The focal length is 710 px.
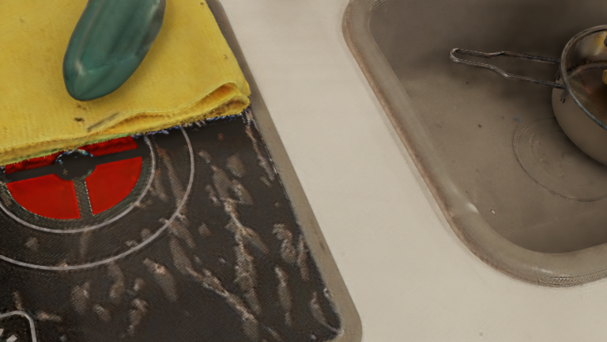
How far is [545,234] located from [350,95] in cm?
13.0

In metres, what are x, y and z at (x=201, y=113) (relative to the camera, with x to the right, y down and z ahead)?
(-0.041, -0.023, 0.292)

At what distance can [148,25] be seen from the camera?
0.294 metres

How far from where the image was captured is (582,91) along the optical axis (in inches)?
16.87

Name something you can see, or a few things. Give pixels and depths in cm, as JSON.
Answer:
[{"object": "silver metal pan", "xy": [586, 66], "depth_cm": 44.0}, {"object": "green toy vegetable", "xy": [94, 49], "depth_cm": 27.2}]

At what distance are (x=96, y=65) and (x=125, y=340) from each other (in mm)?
105

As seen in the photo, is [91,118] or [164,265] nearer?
[164,265]

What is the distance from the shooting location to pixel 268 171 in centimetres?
28.3

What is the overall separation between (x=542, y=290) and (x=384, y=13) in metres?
0.168

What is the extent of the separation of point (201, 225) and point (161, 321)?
4.1 centimetres

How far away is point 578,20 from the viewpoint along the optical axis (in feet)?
1.416

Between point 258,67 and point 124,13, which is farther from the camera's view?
point 258,67

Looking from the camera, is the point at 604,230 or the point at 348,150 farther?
the point at 604,230

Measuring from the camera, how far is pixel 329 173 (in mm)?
291

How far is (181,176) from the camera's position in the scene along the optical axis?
10.92 inches

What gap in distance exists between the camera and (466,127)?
40.4 centimetres

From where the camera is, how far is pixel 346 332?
244 mm

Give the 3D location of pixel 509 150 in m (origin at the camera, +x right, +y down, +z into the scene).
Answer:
(0.114, -0.011, 0.397)
